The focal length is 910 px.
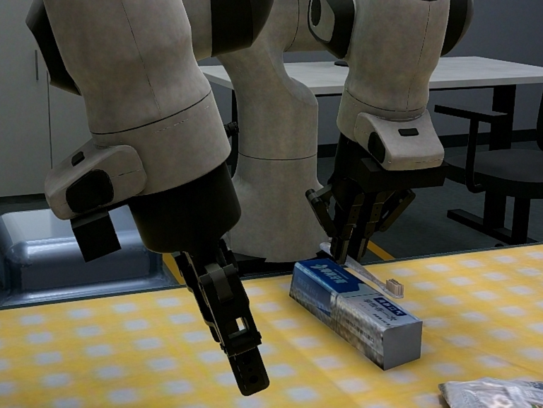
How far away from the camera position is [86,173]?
0.590m

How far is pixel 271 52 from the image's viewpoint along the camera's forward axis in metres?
1.171

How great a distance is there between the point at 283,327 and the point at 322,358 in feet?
0.302

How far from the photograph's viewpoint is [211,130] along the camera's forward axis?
0.605m

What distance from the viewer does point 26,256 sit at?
123.6cm

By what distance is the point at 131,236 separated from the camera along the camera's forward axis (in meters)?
1.301

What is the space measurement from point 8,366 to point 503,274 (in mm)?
670

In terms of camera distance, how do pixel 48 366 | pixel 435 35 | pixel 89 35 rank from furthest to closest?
pixel 48 366 → pixel 435 35 → pixel 89 35

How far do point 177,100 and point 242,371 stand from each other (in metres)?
0.194

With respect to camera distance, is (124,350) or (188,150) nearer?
(188,150)

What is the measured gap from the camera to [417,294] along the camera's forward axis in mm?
1165

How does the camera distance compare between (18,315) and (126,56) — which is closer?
(126,56)

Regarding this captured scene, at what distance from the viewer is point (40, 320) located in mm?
1056

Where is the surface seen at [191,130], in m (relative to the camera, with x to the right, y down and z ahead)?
(-0.052, -0.048, 0.592)

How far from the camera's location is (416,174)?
0.923 meters

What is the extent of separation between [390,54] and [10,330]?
1.718ft

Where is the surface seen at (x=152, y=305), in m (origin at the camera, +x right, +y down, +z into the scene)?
(-0.146, 0.124, 1.108)
